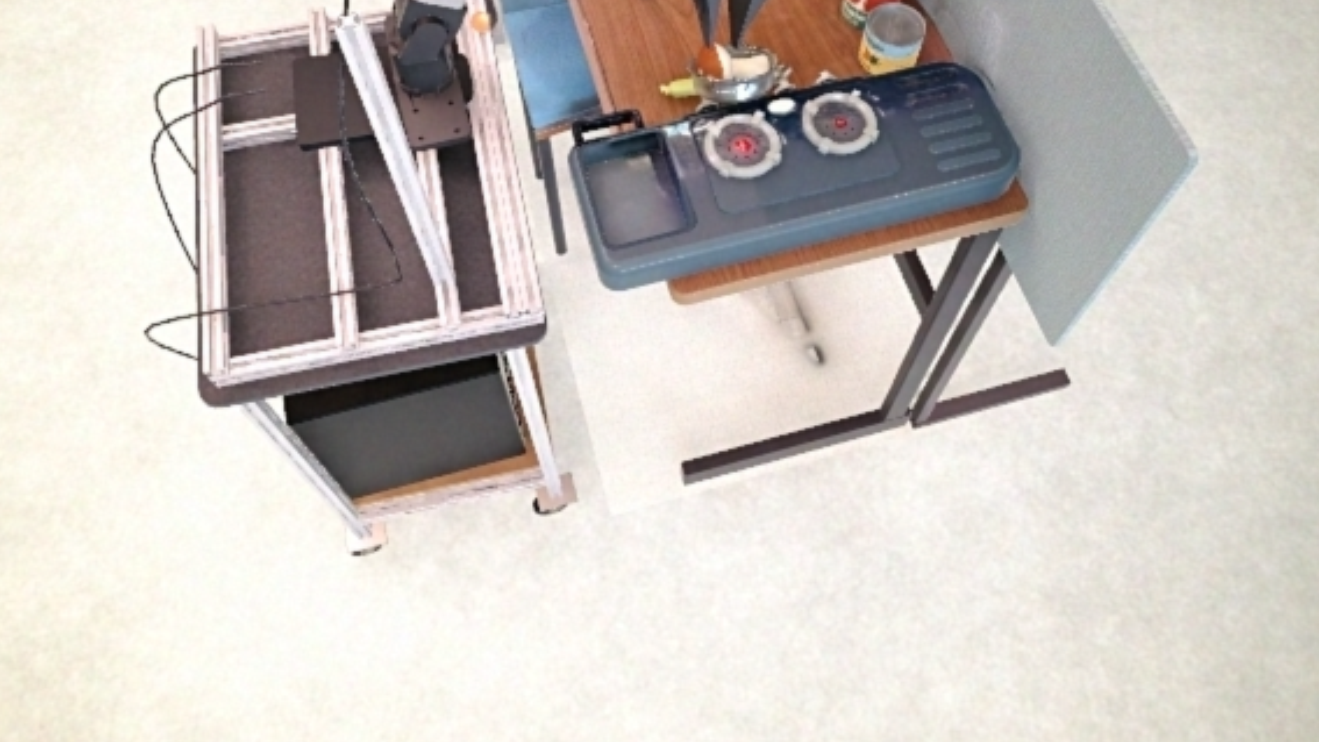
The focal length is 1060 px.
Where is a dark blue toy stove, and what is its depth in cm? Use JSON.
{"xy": [903, 173], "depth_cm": 112.1}
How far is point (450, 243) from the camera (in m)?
1.17
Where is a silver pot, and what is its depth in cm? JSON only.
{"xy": [726, 87], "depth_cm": 114.0}
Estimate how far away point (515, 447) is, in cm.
152.1
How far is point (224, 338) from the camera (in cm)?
107.6
